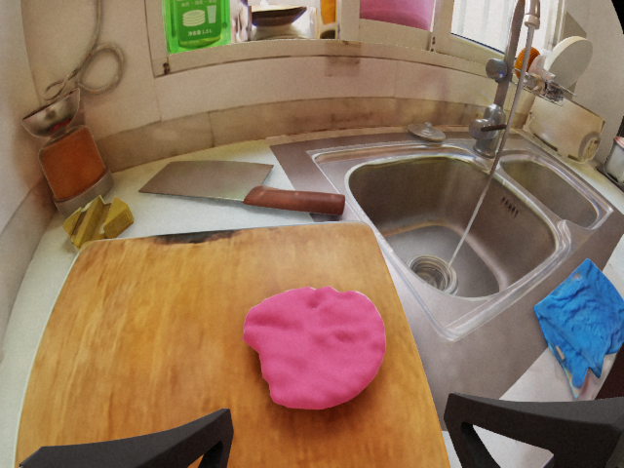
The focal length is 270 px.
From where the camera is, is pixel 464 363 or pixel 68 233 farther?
pixel 68 233

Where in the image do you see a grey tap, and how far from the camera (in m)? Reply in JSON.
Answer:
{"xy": [493, 112], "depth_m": 0.404}

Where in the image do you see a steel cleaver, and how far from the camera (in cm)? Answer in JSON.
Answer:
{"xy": [222, 177], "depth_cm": 35.1}

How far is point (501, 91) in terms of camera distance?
1.237 feet

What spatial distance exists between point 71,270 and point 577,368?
51.1cm

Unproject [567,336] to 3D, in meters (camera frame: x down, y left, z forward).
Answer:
(0.104, -0.259, 0.169)

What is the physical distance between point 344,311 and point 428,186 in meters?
0.461

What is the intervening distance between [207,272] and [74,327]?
133mm

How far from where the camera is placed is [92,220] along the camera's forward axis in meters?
0.271

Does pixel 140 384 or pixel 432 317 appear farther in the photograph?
pixel 432 317

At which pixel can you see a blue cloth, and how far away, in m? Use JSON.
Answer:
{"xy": [589, 304], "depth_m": 0.191}

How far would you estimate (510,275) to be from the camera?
0.435m

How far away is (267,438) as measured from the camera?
0.386 feet

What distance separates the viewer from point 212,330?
0.168 m

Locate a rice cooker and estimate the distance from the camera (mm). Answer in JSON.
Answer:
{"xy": [579, 142], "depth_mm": 469}

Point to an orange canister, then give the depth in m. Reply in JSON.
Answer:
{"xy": [65, 174], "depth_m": 0.265}

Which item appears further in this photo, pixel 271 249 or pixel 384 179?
pixel 384 179

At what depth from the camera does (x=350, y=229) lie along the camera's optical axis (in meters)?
0.244

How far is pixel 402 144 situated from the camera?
0.469 meters

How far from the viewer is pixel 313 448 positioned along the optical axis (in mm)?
114

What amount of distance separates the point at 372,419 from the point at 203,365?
10.9cm

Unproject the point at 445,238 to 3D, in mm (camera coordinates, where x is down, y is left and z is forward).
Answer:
(10, -292, 542)
